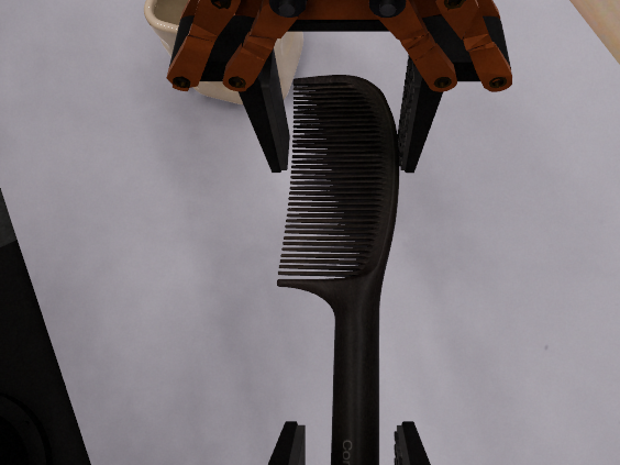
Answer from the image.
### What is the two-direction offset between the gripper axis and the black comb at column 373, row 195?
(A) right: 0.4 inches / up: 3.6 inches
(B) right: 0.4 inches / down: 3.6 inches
(A)

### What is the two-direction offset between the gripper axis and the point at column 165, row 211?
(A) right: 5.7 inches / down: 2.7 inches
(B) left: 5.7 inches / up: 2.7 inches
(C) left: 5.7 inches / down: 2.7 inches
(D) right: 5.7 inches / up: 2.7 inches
(B)

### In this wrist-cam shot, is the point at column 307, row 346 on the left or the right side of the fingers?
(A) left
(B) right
(A)

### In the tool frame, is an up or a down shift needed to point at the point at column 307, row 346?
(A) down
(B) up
(A)

